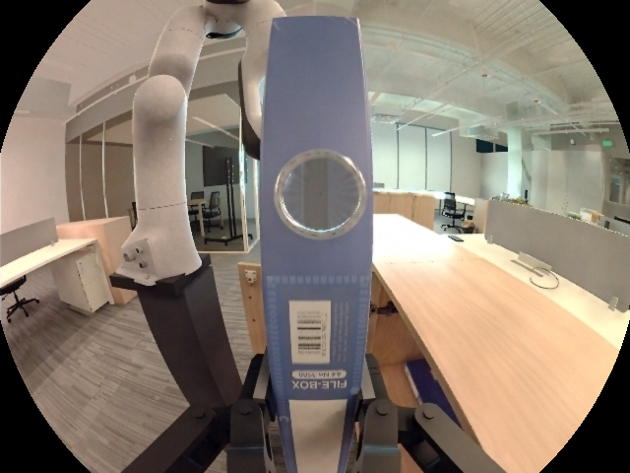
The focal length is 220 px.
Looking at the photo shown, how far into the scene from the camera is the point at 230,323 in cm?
169.3

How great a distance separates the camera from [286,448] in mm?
82

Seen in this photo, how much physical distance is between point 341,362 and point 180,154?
44.5cm

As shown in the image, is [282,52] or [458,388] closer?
[282,52]

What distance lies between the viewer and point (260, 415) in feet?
0.21

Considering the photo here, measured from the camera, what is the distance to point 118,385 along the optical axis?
0.82 meters

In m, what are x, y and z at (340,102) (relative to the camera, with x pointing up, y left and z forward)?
(0.045, -0.009, 0.067)

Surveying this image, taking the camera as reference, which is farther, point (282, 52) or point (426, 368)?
point (426, 368)

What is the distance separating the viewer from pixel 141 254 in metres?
0.35

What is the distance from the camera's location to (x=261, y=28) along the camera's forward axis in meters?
0.32

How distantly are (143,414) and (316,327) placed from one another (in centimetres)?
149.8

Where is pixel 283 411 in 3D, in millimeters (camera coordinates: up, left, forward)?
(-78, 14, 78)

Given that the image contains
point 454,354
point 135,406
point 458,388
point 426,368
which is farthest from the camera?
point 135,406

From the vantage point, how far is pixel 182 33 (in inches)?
10.53

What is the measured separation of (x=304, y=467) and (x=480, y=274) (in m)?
0.64

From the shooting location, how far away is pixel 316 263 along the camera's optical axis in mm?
72

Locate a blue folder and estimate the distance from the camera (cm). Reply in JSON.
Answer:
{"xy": [315, 225], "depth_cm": 7.0}

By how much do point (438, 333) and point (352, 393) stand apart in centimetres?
31.7
